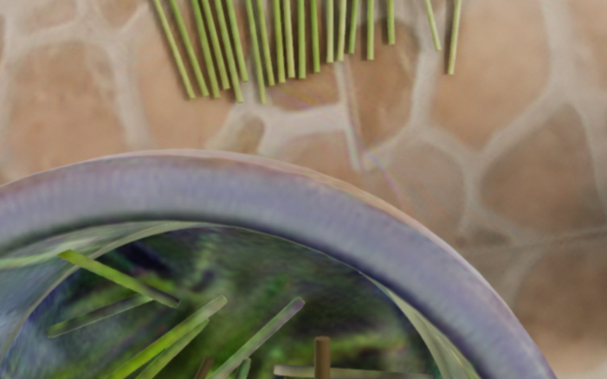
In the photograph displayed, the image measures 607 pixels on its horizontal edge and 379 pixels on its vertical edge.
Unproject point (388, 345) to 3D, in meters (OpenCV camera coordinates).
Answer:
(0.034, 0.062, 0.245)

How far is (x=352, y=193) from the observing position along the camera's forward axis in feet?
0.581

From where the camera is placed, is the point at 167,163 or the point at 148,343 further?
the point at 148,343

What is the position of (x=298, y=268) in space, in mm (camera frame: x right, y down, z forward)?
(-2, 31, 246)

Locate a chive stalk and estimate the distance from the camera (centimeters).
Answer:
(300,47), 43.4 centimeters

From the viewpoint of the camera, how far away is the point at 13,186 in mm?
175

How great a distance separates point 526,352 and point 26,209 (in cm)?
14.4

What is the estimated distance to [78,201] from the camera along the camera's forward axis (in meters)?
0.174

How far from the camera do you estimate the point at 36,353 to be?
0.250 metres

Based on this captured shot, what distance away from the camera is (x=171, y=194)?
0.172 meters

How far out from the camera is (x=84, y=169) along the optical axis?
174 millimetres

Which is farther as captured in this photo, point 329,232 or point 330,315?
point 330,315

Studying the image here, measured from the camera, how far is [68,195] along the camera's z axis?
17.4 cm

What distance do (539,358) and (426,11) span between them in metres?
0.305

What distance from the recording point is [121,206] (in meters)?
0.173

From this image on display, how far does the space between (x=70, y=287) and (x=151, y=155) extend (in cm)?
10.4

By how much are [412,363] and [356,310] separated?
0.032 m
